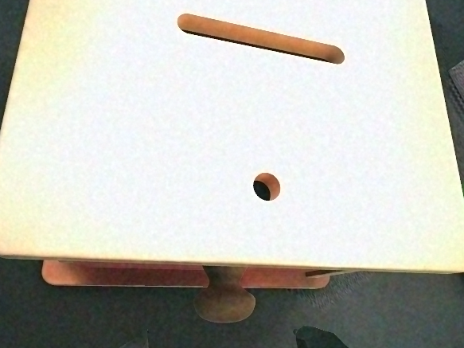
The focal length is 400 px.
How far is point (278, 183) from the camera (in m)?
0.121
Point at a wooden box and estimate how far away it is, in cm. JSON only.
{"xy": [117, 111], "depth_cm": 11.1}
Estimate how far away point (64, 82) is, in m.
0.109
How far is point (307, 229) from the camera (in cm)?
11.8
